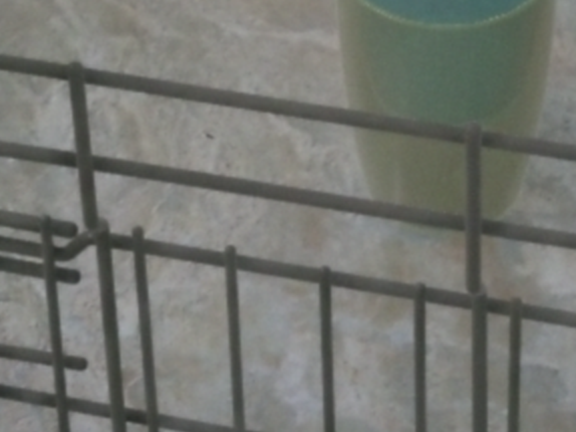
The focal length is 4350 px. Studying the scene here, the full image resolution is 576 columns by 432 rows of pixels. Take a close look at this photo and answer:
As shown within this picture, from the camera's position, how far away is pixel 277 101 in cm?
123.1

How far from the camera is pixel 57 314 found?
1.335 meters

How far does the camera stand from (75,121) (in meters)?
1.251

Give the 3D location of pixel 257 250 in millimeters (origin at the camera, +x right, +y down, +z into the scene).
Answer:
(-11, 12, 1525)

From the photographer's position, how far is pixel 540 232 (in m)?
1.242

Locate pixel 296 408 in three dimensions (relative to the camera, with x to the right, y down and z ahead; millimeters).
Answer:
(3, 65, 1473)

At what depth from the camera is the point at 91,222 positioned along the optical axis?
4.207 ft

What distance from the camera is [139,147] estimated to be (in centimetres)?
156.1

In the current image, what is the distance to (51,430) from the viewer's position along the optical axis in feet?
4.816

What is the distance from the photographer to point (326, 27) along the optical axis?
63.11 inches

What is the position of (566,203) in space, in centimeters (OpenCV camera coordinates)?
(9.9, -0.4, 153.8)

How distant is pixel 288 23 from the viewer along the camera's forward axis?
1.605 meters
